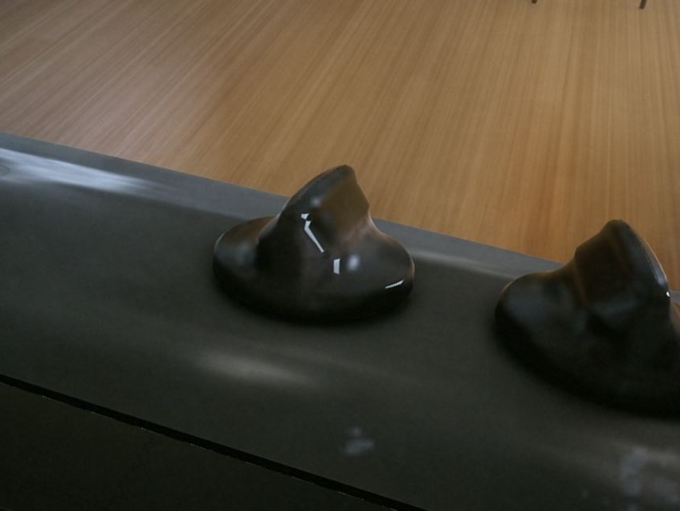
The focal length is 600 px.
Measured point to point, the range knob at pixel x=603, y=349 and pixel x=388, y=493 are 54 mm apart.
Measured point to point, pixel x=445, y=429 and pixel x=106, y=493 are 60 mm apart.
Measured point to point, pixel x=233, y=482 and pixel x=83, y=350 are 45 mm apart.
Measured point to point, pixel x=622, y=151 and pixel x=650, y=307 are 1680 mm apart.
